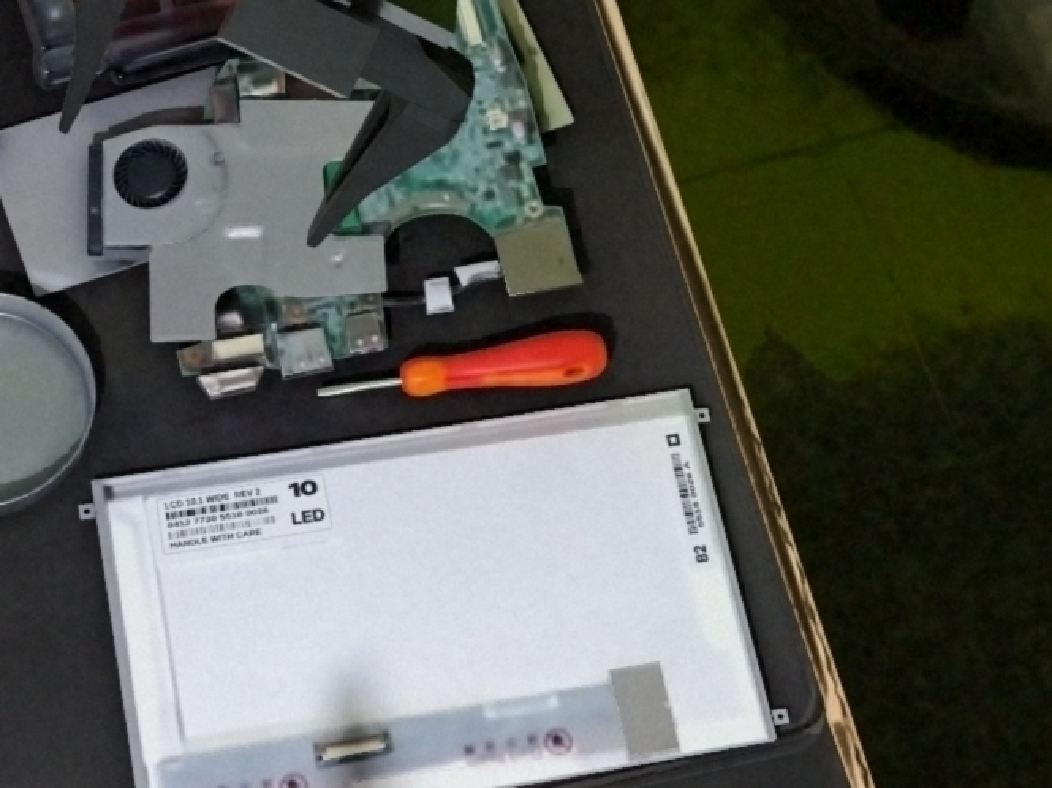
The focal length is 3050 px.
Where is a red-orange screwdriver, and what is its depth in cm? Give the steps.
Location: (546, 358)
Opposite edges: (318, 392), (607, 351)
Size in the image = √((607 − 318)² + (392 − 351)²) = 292 px
Real size ≈ 11.4 cm
Distance from the camera = focal length × real size ÷ size in the image = 3050 × 11.4 ÷ 292 = 119.1 cm
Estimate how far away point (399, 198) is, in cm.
122.9
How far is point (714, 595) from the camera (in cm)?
116.4
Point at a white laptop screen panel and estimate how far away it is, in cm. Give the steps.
Location: (413, 644)
Opposite edges: (117, 664), (733, 569)
Size in the image = √((733 − 117)² + (664 − 569)²) = 623 px
Real size ≈ 23.6 cm
Distance from the camera = focal length × real size ÷ size in the image = 3050 × 23.6 ÷ 623 = 115.5 cm
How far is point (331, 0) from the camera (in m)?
0.912
